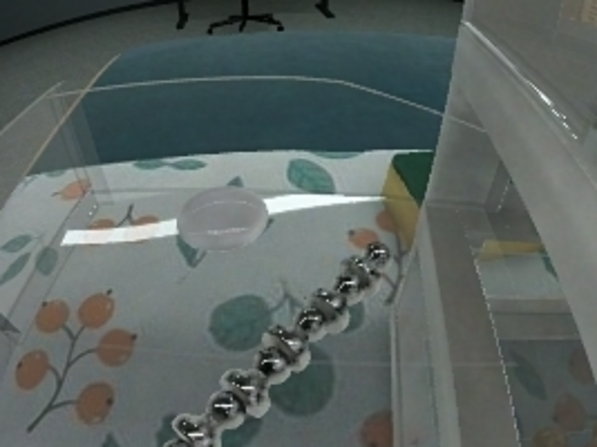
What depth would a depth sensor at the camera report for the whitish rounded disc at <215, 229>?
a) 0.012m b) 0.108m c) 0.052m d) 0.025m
b

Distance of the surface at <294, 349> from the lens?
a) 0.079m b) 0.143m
a

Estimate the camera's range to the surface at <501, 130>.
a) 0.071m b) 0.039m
a

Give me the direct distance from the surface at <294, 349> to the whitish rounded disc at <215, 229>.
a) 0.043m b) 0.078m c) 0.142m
a

